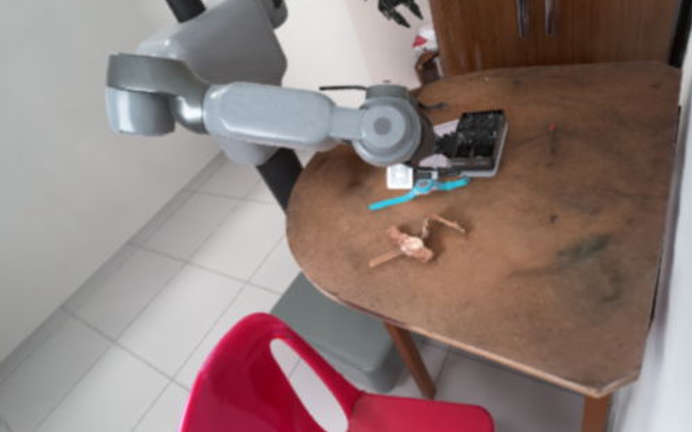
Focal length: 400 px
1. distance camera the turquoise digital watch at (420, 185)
It's roughly 31.5 inches from the lens.
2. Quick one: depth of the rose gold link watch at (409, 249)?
27.2 inches or so.
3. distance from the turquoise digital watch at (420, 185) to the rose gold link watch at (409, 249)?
About 6.5 inches.
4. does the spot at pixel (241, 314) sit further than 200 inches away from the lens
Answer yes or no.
No.
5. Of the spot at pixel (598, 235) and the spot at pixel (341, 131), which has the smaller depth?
It looks like the spot at pixel (341, 131) is nearer.
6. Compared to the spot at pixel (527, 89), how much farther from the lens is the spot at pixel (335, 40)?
My estimate is 53.0 inches.
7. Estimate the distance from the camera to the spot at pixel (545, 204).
Roughly 27.1 inches.
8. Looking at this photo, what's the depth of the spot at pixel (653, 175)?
Depth: 25.7 inches.
